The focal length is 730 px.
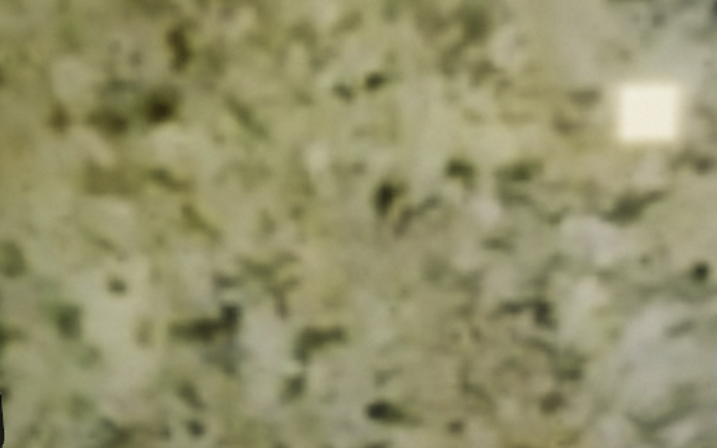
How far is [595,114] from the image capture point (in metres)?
0.13

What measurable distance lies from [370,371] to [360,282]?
18 millimetres

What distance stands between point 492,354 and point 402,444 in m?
0.03

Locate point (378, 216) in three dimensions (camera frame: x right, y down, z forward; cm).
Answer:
(0.4, -0.1, 13.1)

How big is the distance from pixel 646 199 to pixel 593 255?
1.4 cm

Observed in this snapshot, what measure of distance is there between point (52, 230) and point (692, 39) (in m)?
0.12

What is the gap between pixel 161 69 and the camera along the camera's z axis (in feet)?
0.41

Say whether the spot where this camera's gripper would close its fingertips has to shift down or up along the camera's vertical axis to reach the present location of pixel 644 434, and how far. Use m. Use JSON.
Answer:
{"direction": "down", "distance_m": 0.028}

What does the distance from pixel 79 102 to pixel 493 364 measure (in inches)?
3.49

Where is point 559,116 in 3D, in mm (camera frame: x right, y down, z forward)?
(35, -19, 127)

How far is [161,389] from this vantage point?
0.14 meters

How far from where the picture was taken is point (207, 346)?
13.6 cm

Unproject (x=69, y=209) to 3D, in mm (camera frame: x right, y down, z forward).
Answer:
(-52, -3, 131)

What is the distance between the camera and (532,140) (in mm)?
128

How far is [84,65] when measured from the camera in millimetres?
125

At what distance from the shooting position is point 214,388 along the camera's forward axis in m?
0.14

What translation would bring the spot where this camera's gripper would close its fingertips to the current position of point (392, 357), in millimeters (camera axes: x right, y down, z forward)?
(6, 13, 43)

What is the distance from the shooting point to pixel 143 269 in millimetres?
133

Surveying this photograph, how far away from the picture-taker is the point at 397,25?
0.407 ft

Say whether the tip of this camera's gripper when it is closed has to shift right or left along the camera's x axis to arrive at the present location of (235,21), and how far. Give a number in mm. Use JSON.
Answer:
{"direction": "left", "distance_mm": 21}

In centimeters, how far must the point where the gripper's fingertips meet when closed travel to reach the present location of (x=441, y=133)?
4.7

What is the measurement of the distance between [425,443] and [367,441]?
0.01 metres
